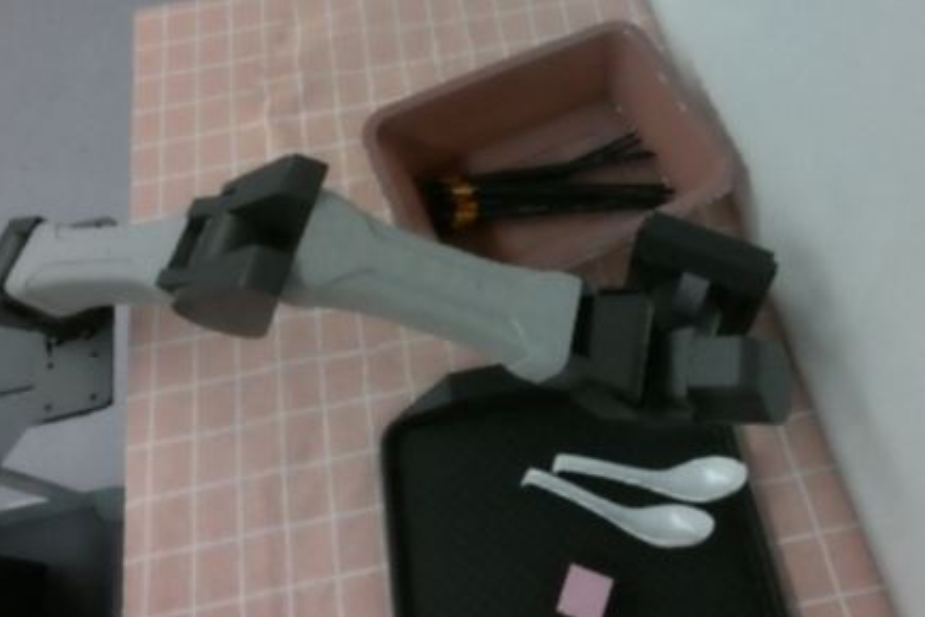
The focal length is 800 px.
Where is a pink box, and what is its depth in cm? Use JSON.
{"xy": [490, 124], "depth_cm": 83.3}
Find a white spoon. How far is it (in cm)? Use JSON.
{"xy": [713, 473], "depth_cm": 67.2}
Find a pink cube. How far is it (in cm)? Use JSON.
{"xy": [594, 586], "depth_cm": 61.3}
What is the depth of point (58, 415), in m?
0.721
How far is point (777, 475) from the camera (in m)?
0.682
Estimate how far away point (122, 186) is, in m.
1.731
